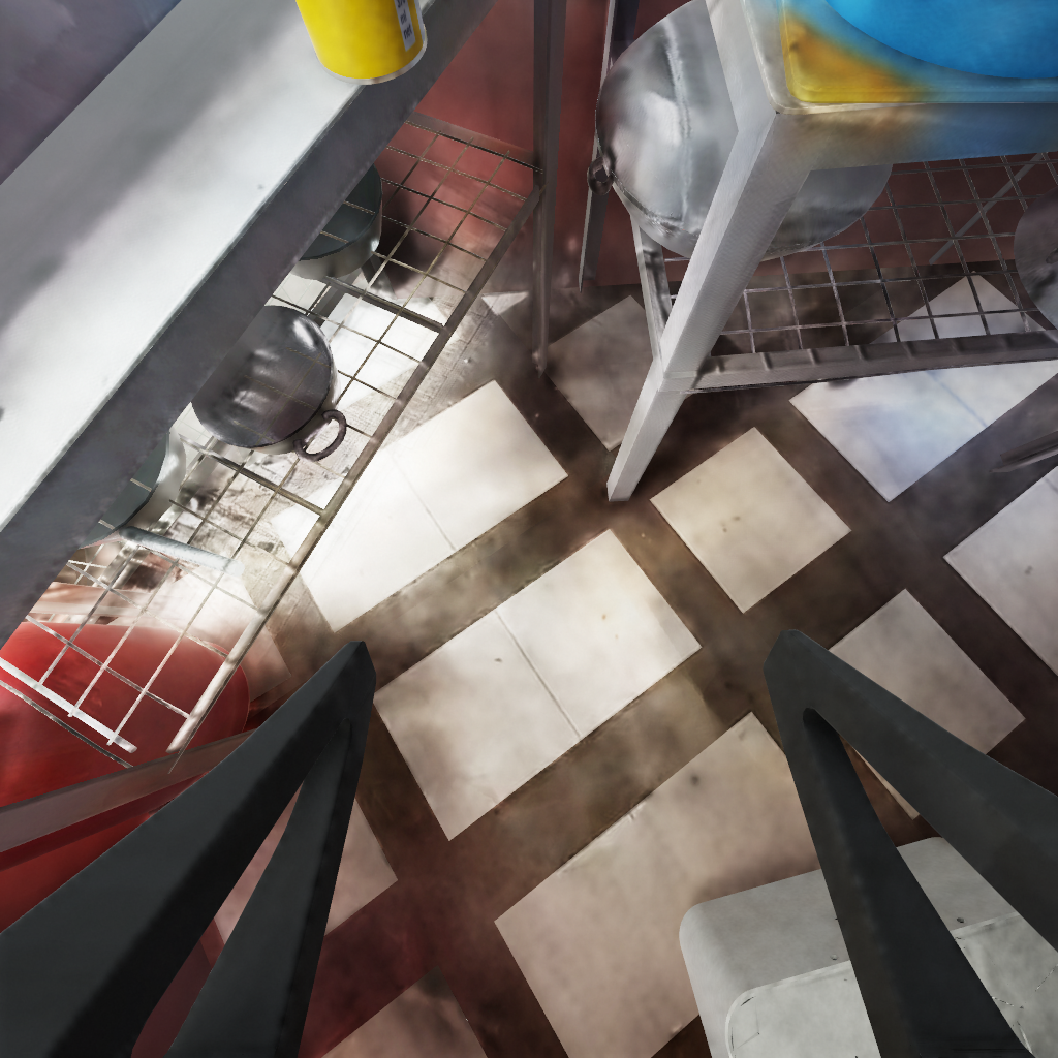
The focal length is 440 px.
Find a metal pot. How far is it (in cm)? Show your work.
Location: (241, 393)
Edge pixels: (246, 448), (328, 341)
Span in pixels = sqrt((328 - 246)^2 + (448 - 341)^2) = 135 px
Actual span: about 15.4 cm
Distance = focal length * actual span / span in pixels = 440 * 15.4 / 135 = 50.2 cm
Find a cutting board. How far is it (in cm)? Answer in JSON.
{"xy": [832, 58], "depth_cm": 25.5}
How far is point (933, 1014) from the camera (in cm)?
6.6
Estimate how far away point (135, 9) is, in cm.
25.0
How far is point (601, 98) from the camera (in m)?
0.50
